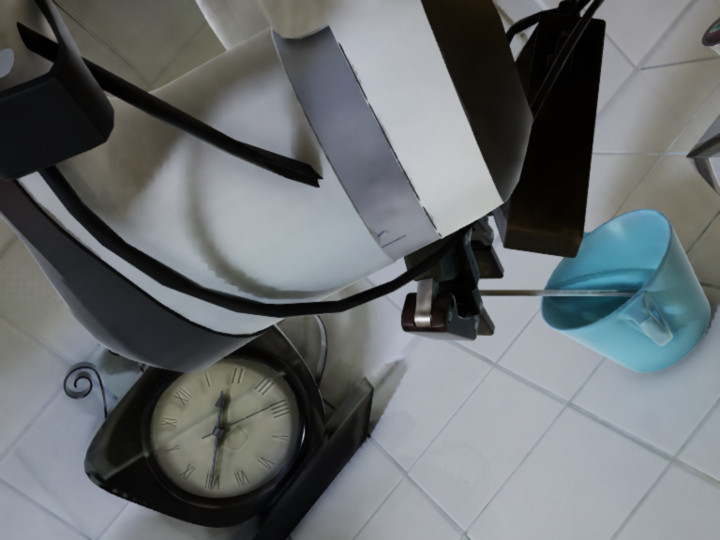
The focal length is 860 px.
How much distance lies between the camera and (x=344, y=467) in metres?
0.766

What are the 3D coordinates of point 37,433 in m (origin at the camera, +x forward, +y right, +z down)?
(0.737, -0.277, 0.140)

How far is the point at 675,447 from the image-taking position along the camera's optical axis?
48.2 cm

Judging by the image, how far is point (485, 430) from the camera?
0.637 meters

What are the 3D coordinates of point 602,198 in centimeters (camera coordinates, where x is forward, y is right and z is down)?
(74.0, 20.8, -6.2)

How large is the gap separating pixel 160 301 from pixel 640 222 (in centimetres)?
36.6

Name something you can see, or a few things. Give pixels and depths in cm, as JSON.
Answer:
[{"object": "thin stick", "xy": [612, 293], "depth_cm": 54.3}, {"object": "black clock", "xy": [273, 418], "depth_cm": 75.0}]

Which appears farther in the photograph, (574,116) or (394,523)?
(394,523)

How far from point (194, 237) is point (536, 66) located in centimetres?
22.5

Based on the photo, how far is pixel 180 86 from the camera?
29.3 cm

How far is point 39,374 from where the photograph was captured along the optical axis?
73.1cm

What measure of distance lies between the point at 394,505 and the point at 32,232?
46.2 cm

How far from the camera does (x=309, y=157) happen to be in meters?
0.270

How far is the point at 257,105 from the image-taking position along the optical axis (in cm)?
27.4

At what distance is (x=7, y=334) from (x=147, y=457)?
0.156m

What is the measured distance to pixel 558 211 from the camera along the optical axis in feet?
1.268

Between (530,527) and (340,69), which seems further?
(530,527)

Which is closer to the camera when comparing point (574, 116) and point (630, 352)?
point (574, 116)
